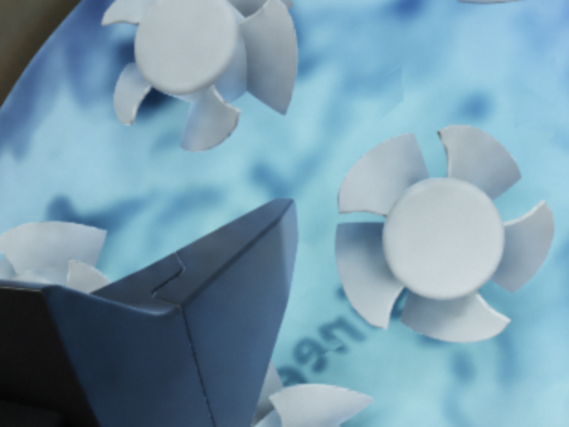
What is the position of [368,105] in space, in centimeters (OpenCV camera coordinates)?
(2.0, -2.6, 12.7)

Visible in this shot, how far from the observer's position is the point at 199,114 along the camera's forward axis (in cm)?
11.6

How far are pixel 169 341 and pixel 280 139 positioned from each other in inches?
2.99

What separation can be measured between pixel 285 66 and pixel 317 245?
0.043m

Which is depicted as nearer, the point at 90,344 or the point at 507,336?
the point at 90,344

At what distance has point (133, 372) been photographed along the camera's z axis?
0.179 feet

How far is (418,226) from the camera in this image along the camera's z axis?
0.099 metres

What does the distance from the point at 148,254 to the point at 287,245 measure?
0.051m

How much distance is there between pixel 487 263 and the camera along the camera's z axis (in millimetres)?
97

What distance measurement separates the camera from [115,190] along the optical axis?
137mm

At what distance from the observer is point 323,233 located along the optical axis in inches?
5.07

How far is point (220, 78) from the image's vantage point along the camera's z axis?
108 mm

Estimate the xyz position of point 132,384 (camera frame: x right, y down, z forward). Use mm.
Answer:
(-17, 18, 54)

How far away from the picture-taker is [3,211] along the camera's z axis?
14.0 centimetres

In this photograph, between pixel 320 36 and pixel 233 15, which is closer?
pixel 233 15

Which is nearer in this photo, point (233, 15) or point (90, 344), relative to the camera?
point (90, 344)

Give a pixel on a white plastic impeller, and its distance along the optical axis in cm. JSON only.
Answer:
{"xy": [468, 233], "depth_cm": 9.7}

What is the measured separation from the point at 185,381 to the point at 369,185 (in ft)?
0.184
